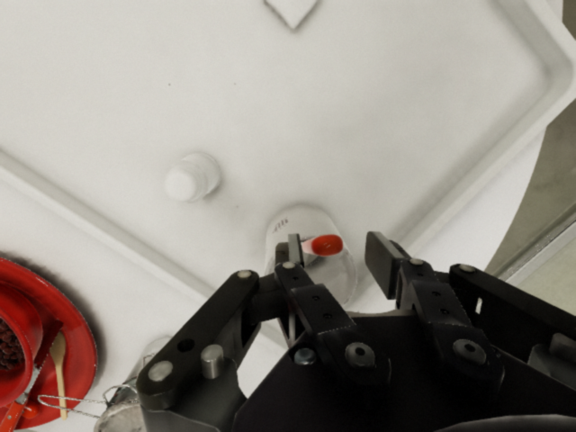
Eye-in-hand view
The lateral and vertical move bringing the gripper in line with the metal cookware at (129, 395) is seven inches left and eight inches down.
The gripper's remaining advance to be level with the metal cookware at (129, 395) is three inches.
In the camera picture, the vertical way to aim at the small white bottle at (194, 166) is up.
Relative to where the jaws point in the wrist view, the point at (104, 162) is one inch up.
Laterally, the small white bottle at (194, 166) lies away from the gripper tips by four inches left.
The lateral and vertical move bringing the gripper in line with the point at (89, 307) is ten inches left and six inches down.
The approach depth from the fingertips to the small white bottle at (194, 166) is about four inches.
